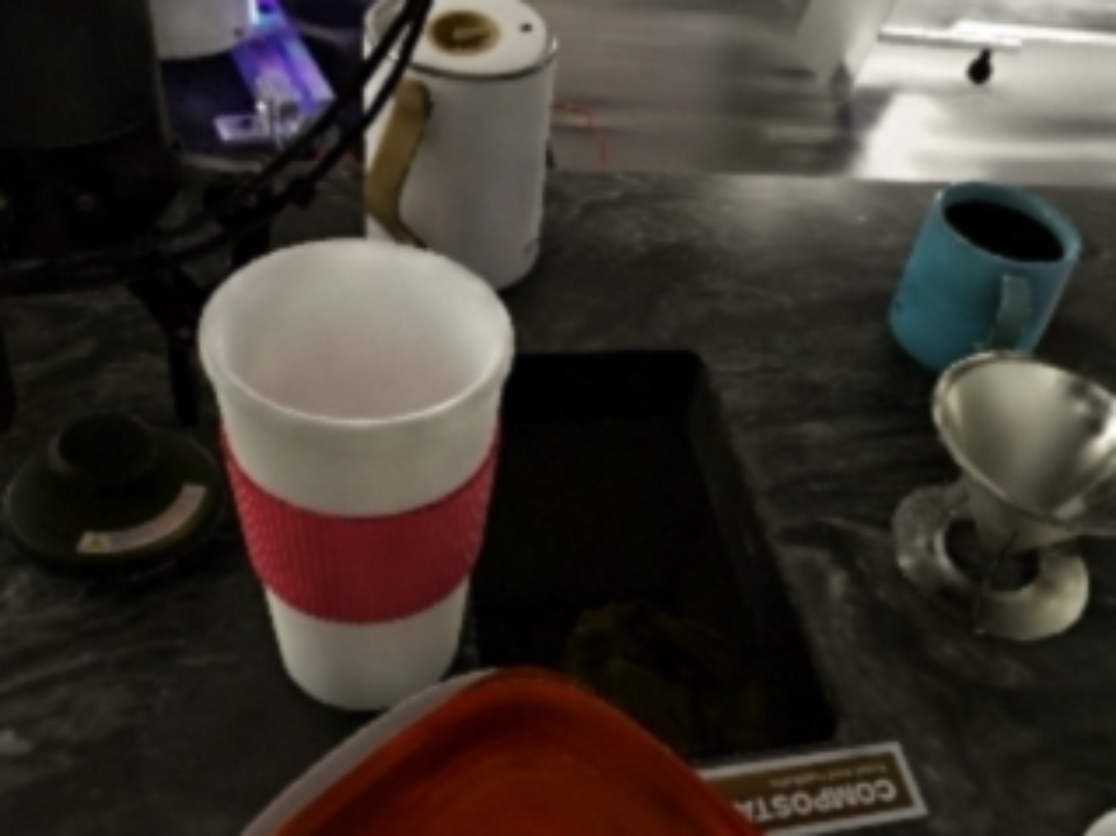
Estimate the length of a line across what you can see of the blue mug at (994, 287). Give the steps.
Physical size ≈ 8.2 cm
Edges: (913, 251), (1052, 313)
Apparent size = sqrt((1052 - 913)^2 + (313 - 251)^2) = 152 px
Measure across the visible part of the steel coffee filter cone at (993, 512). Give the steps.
Physical size ≈ 13.1 cm
Edges: (918, 594), (1113, 385)
Apparent size = sqrt((1113 - 918)^2 + (594 - 385)^2) = 286 px
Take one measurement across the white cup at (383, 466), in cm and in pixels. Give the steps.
Physical size ≈ 8.2 cm
Edges: (238, 501), (500, 438)
Apparent size = sqrt((500 - 238)^2 + (501 - 438)^2) = 269 px
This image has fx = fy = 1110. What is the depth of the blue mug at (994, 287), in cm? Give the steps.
Distance from the camera = focal length * physical size / apparent size = 1110 * 8.2 / 152 = 59.9 cm
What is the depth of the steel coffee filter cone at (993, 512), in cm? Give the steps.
Distance from the camera = focal length * physical size / apparent size = 1110 * 13.1 / 286 = 50.8 cm
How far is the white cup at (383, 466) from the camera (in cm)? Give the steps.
Distance from the camera = focal length * physical size / apparent size = 1110 * 8.2 / 269 = 33.8 cm
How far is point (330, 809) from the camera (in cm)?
33.2
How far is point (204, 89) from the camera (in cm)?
91.3
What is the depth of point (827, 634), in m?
0.49
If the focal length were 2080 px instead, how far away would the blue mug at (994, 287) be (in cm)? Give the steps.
Distance from the camera = focal length * physical size / apparent size = 2080 * 8.2 / 152 = 112.2 cm
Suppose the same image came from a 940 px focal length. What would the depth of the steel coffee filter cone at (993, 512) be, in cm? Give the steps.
Distance from the camera = focal length * physical size / apparent size = 940 * 13.1 / 286 = 43.1 cm
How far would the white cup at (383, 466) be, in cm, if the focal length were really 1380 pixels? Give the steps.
Distance from the camera = focal length * physical size / apparent size = 1380 * 8.2 / 269 = 42.1 cm
